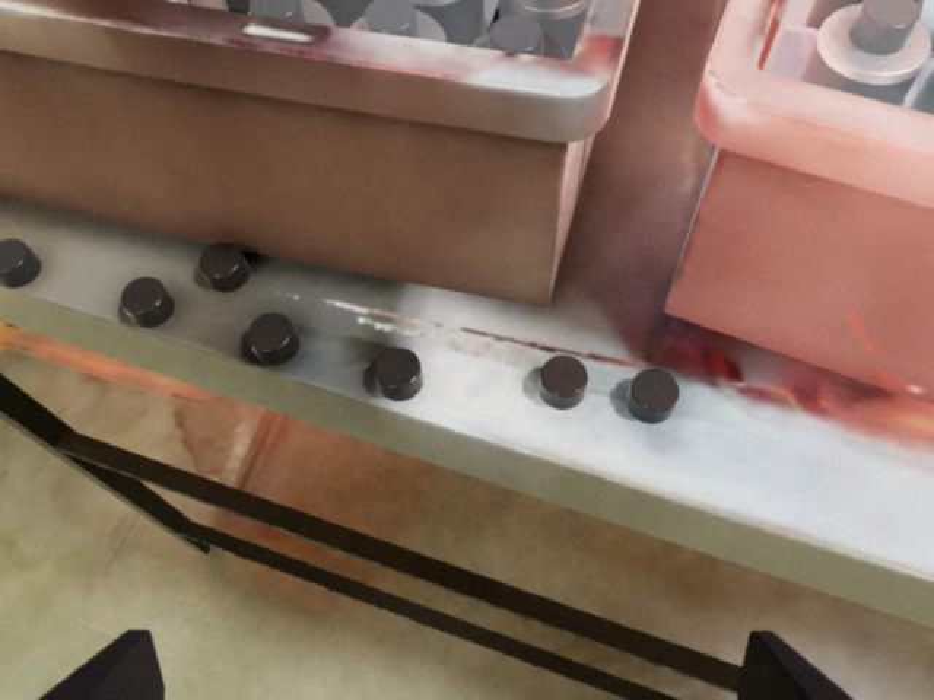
Query: How far is the surface at x=421, y=15 from me, looking through this camera? Tell me briefly.
Result: 25.9 centimetres from the camera.
Query: Relative to the hand, does the surface at x=421, y=15 fall on the left or right? Tell me briefly.
Result: I'm going with left.
Query: So how far away from us is the surface at x=473, y=29 in this picture? Tell me briefly.
Result: Close to 28.3 centimetres.
Query: Which way is the dark cap seen at x=561, y=376 from the fingertips, left or right, and how far? Tell me briefly.
Result: Maybe 3.6 centimetres right.
Query: Q: Based on the wrist camera image, which vertical direction must the end effector shift to point directly at the surface at x=235, y=13? Tell me briefly.
Result: Go up to aim at the surface at x=235, y=13.
Query: Alignment to the surface at x=473, y=29, two components please: lateral and vertical. Tell me briefly.
Result: The move is 0.5 centimetres right and 6.7 centimetres up.
Query: How far left/right must the TCP travel to sit in line with the surface at x=235, y=13? Tell me briefly.
Result: My estimate is 5.9 centimetres left.
